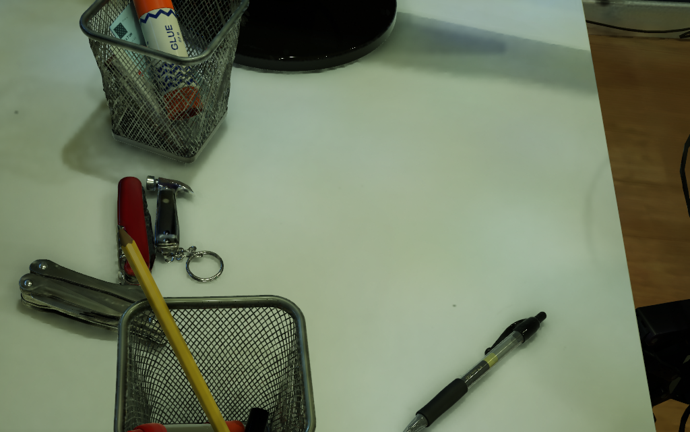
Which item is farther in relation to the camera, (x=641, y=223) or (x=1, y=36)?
(x=641, y=223)

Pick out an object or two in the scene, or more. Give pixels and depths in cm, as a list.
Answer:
- black pen (510, 339): 70.2 cm
- wire mesh basket (302, 371): 54.8 cm
- yellow pencil (189, 365): 57.2 cm

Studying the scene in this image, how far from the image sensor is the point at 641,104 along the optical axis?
2094mm

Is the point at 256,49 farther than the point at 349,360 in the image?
Yes

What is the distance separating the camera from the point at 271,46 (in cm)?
88.4

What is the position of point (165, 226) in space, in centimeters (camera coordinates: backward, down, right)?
(-73.4, 0.7, -12.4)

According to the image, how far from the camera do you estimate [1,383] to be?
652 mm

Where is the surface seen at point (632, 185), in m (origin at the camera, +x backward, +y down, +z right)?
(-1.929, -0.056, 0.522)

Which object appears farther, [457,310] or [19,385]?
[457,310]

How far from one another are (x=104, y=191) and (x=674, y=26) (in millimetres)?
1745

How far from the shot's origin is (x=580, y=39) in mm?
963

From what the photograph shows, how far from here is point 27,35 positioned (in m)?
0.888

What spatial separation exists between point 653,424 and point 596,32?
1.672 metres

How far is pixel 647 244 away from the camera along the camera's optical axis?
1829 millimetres

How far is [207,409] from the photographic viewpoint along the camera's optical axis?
578 millimetres

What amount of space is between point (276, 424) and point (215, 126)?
0.285m

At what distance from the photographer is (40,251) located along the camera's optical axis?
72.8 centimetres

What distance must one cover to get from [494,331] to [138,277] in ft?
0.880
